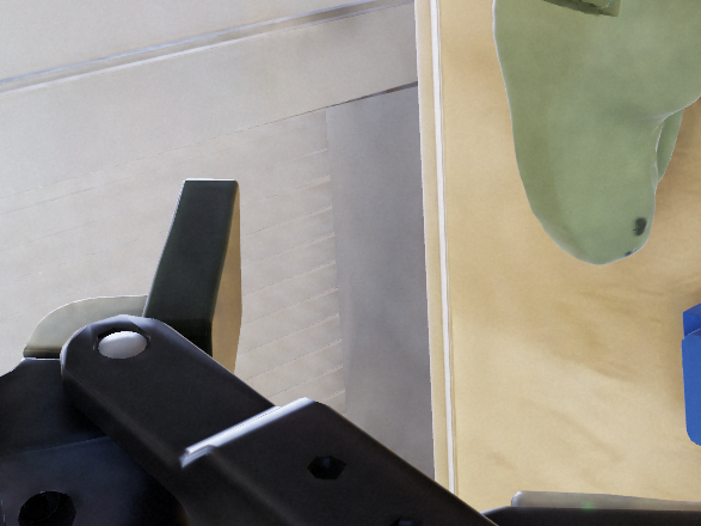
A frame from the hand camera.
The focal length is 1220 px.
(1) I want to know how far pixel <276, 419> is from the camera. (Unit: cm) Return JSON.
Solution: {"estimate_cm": 10}
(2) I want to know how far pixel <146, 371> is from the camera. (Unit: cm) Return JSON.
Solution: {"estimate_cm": 11}
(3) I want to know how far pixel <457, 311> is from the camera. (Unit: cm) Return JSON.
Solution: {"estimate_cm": 36}
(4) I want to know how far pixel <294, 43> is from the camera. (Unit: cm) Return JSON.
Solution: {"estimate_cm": 153}
